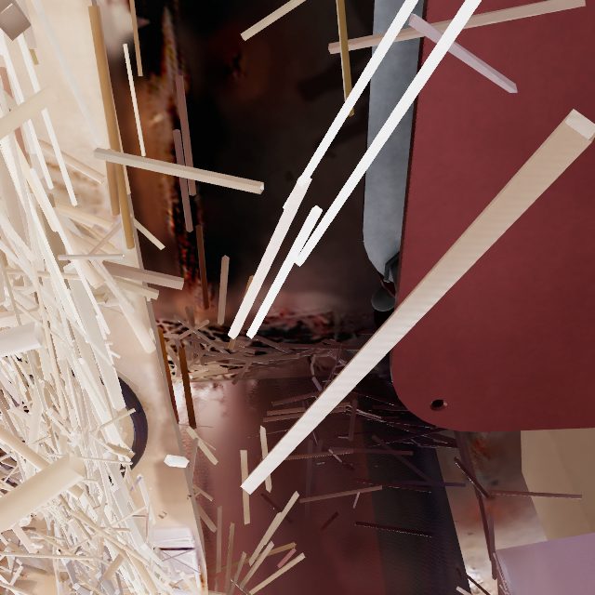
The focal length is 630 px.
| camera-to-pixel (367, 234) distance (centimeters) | 58.8 |
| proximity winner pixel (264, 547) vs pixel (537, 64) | pixel (537, 64) |
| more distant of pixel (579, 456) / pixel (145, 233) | pixel (579, 456) |
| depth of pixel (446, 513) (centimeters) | 73.8 |
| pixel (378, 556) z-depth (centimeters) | 70.0 |
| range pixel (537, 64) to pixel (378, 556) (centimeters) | 56.0 |
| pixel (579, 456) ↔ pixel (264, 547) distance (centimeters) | 40.2 |
